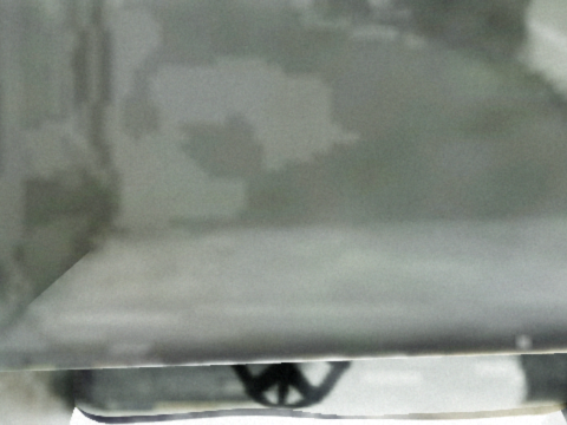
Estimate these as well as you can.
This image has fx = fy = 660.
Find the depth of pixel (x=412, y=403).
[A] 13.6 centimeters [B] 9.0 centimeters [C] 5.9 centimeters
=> B
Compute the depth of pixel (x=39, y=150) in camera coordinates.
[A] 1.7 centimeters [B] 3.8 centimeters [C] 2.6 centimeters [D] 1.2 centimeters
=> B
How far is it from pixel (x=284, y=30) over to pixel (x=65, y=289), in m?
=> 0.021 meters
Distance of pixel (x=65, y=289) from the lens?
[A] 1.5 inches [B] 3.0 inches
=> A
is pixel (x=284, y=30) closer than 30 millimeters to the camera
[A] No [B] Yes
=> A
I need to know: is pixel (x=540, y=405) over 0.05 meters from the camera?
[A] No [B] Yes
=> B
